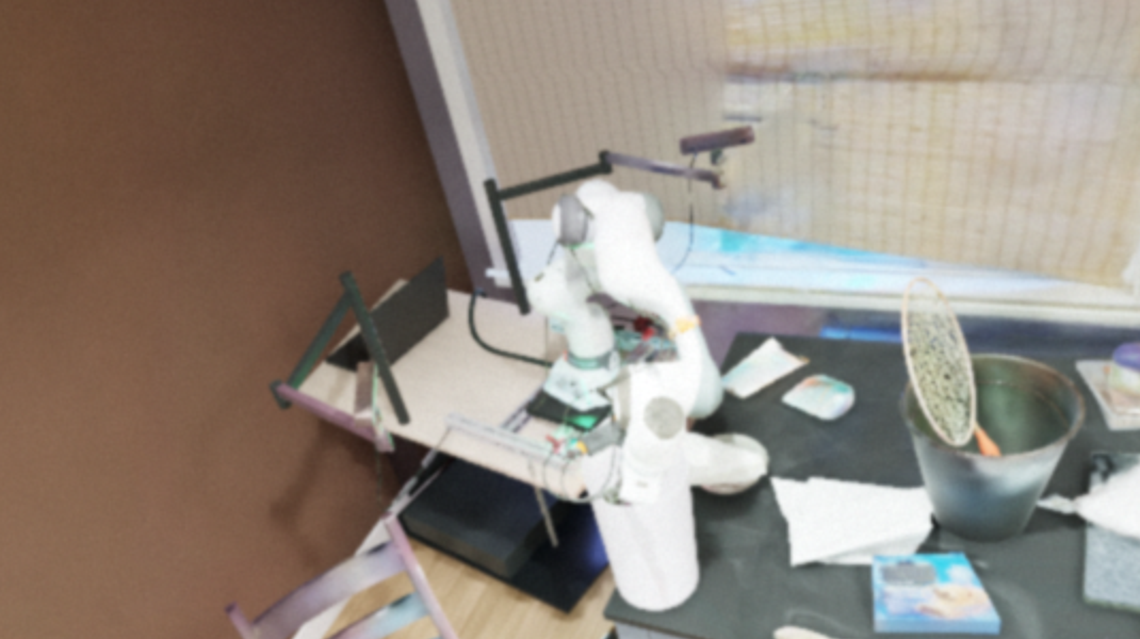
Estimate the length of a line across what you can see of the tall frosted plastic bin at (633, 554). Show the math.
True span ≈ 16.6 cm
Opposite edges: (605, 548), (692, 521)
Span in the image = √((692 - 605)² + (548 - 521)²) = 91 px
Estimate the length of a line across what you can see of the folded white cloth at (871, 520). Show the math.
True span ≈ 26.1 cm
Opposite edges: (788, 520), (930, 520)
Span in the image = 930 - 788 = 142 px
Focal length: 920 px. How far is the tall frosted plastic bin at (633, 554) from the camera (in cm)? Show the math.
Distance from the camera = focal length × true span / span in the image = 920 × 16.6 / 91 = 167.8 cm
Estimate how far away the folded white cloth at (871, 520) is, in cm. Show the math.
Distance from the camera = focal length × true span / span in the image = 920 × 26.1 / 142 = 169.1 cm
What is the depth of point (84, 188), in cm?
209.1
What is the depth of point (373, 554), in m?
1.78
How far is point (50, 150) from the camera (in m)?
2.01
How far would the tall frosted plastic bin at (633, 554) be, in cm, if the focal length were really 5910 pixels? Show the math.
Distance from the camera = focal length × true span / span in the image = 5910 × 16.6 / 91 = 1078.1 cm
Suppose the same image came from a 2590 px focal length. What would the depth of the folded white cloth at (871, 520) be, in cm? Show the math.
Distance from the camera = focal length × true span / span in the image = 2590 × 26.1 / 142 = 476.0 cm
